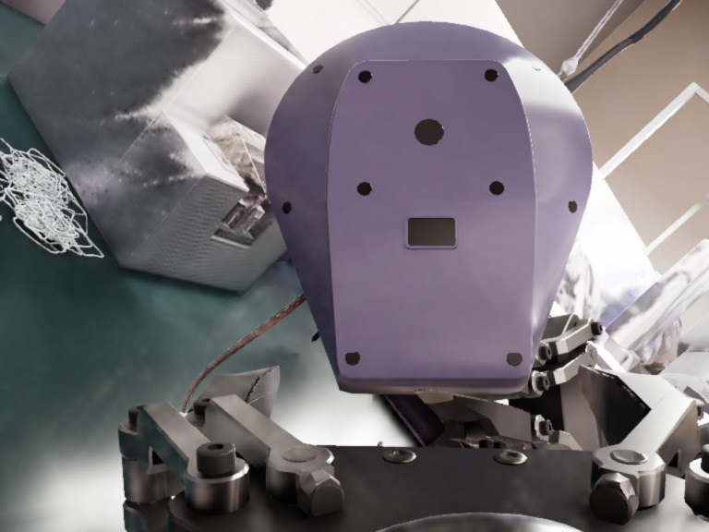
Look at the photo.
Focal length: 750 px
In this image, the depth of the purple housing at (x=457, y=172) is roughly 24.5 cm.
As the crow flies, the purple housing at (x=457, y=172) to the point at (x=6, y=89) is 37.9 cm.
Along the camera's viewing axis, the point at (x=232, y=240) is 48.4 cm out.
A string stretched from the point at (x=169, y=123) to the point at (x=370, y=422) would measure 25.3 cm.
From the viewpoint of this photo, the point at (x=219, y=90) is 45.6 cm away.
